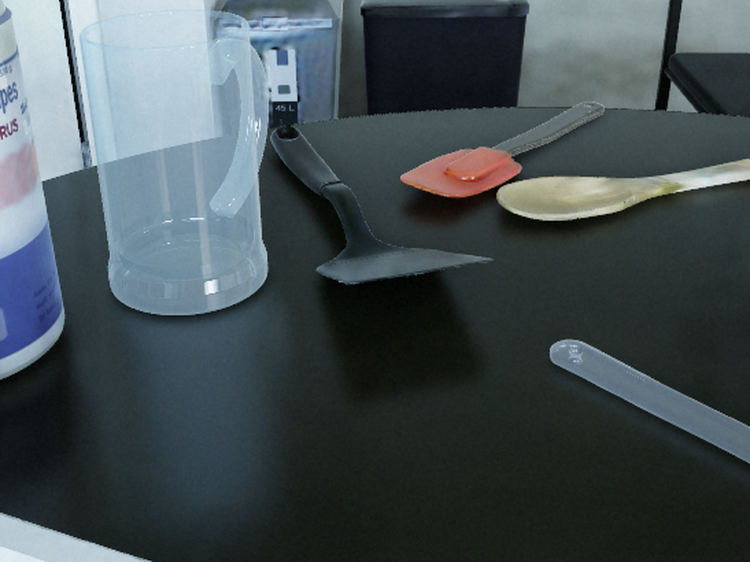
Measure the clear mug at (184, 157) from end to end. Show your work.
True span ≈ 17.5 cm
Endpoints: (166, 9), (204, 312)
Span in pixels = √((204 − 166)² + (312 − 9)²) = 305 px
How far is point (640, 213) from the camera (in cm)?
61.6
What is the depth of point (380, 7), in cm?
197.8
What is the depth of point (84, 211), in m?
0.648
